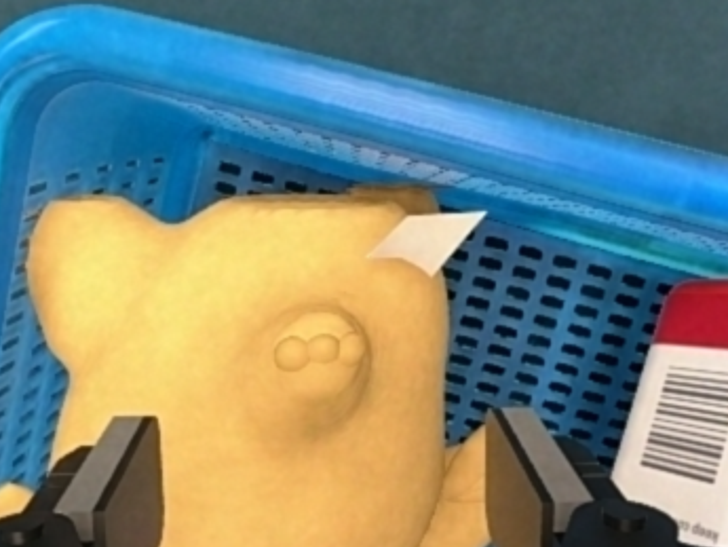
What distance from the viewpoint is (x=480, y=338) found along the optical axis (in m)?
0.33

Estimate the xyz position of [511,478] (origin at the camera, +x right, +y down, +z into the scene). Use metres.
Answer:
(0.021, 0.029, 0.138)

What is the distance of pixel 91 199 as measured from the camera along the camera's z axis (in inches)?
9.97

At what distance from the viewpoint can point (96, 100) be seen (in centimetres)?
24.8

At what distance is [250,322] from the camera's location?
22.1 centimetres

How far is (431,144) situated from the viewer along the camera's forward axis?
21.6cm

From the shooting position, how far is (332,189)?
1.054 ft

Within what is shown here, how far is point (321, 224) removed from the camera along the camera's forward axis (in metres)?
0.23

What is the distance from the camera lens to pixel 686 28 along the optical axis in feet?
1.00

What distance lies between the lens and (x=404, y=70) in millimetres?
316

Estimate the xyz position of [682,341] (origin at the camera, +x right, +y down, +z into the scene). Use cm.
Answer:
(7.9, 1.7, 24.1)

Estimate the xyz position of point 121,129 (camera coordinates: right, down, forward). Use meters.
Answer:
(-0.073, -0.043, 0.275)
